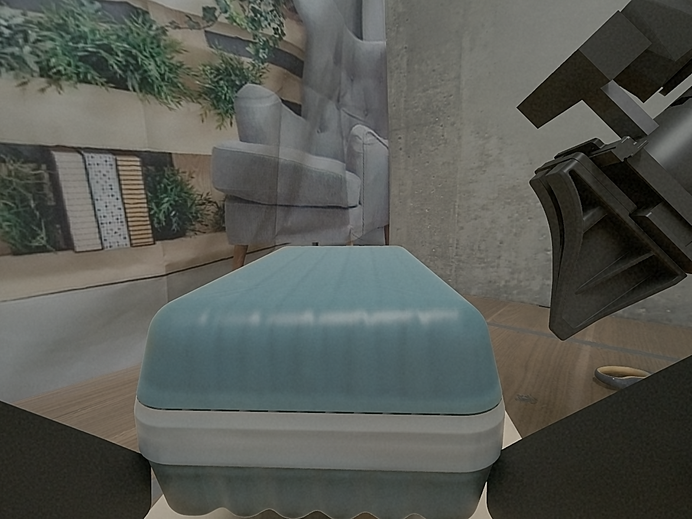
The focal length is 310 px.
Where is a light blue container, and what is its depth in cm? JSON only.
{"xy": [388, 379], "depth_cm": 5.9}
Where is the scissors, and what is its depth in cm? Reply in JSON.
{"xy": [638, 377], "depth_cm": 40.4}
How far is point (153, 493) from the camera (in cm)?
25.0
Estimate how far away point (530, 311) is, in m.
0.75
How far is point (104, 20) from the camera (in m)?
0.40
